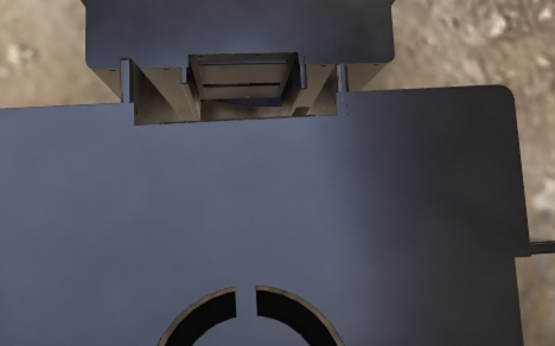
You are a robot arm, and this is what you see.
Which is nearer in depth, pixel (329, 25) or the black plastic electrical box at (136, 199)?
black plastic electrical box at (136, 199)
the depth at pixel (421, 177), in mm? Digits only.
61
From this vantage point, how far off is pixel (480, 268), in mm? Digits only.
61
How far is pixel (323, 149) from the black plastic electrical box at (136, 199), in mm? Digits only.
21
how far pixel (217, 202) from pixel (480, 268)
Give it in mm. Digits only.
30
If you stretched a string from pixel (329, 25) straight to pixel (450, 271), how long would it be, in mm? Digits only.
68
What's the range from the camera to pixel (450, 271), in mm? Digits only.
61
